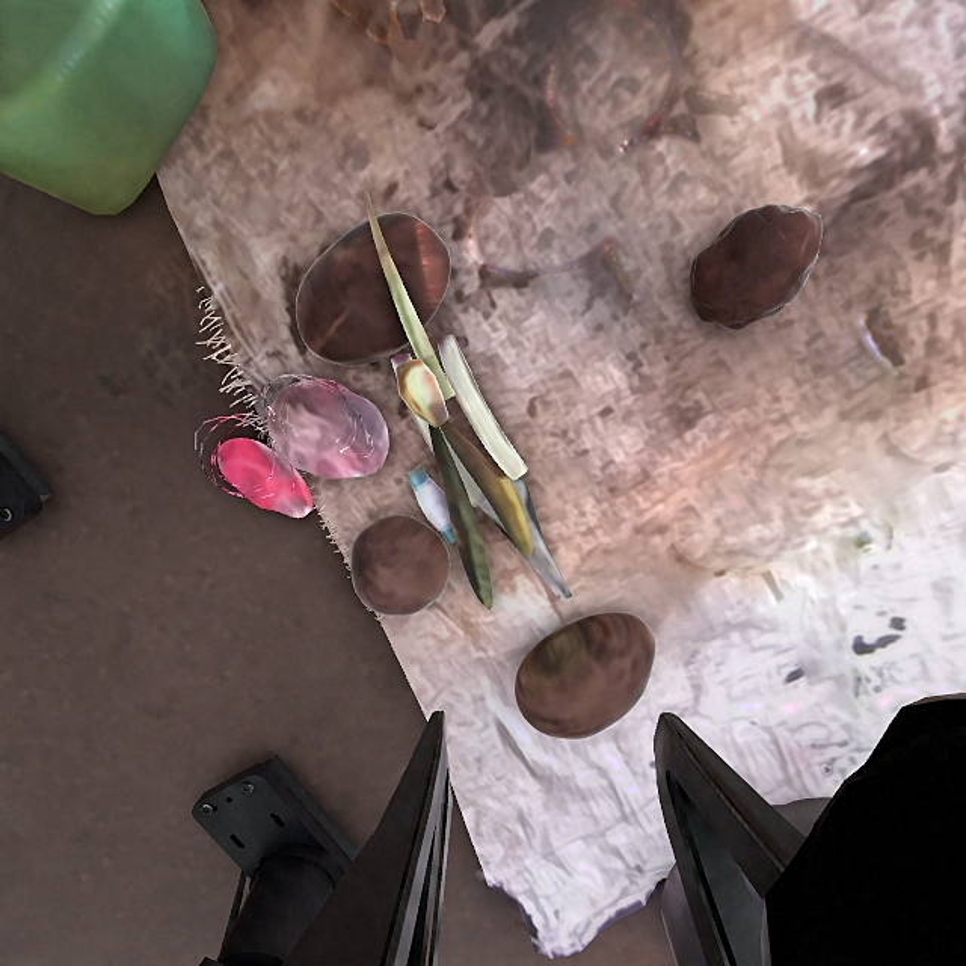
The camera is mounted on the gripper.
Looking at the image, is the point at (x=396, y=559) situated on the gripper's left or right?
left
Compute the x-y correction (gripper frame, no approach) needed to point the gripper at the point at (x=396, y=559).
left 73 millimeters, down 28 millimeters
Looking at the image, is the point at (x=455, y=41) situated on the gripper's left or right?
left
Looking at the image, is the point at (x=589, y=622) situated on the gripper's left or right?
right
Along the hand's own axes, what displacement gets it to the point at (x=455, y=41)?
left 34 millimeters, up 257 millimeters, forward 216 millimeters
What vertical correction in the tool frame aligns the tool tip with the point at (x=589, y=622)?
down 85 millimeters
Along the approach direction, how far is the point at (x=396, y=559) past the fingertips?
127 millimeters
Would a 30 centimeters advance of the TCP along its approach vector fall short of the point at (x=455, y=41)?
no
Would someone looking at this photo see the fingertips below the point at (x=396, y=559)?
yes
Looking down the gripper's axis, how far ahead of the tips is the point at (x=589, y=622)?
135 millimeters
